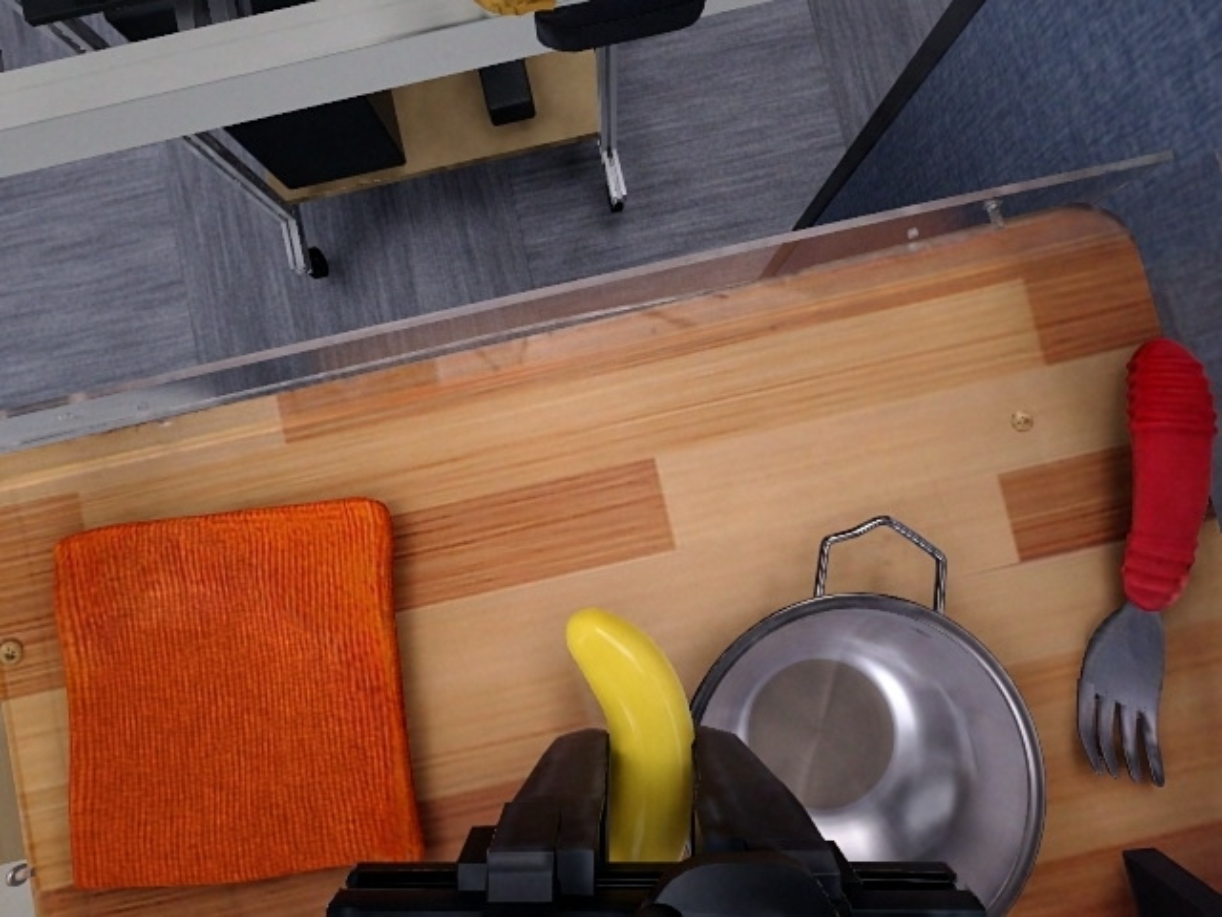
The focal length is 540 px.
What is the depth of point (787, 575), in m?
0.176
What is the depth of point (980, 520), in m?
0.177
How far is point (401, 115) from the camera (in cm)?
71.5
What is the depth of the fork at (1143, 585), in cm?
16.7
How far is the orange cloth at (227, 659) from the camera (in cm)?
16.4
